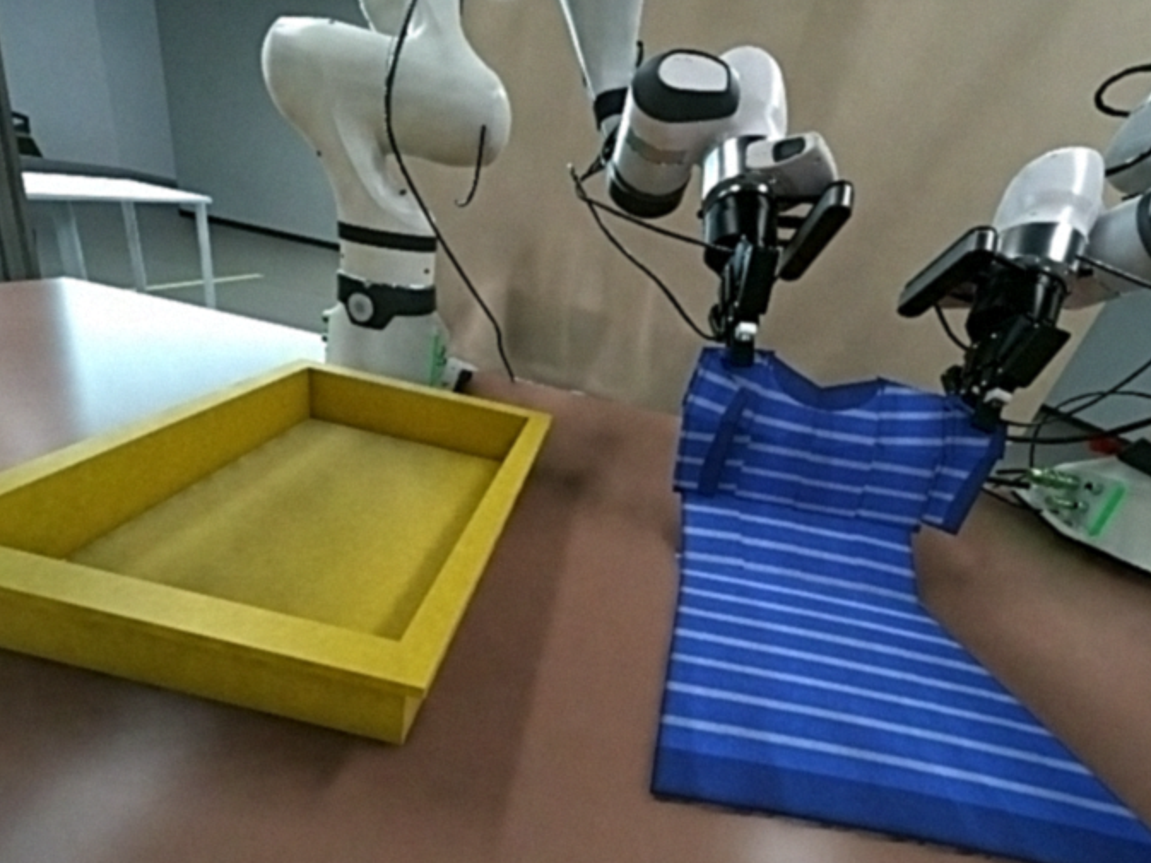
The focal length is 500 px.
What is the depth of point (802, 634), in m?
0.412
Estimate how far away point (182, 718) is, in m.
0.263
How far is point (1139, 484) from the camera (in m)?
0.629
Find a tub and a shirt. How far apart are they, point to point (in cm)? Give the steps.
Tub: pixel (188, 557), depth ~ 35.7 cm
Shirt: pixel (885, 730), depth ~ 34.1 cm
Offset across the image ~ 50.2 cm
Depth offset = 35.7 - 34.1 = 1.6 cm
Straight-line distance = sqrt(offset across the image**2 + depth offset**2) = sqrt(50.2**2 + 1.6**2) = 50.2 cm
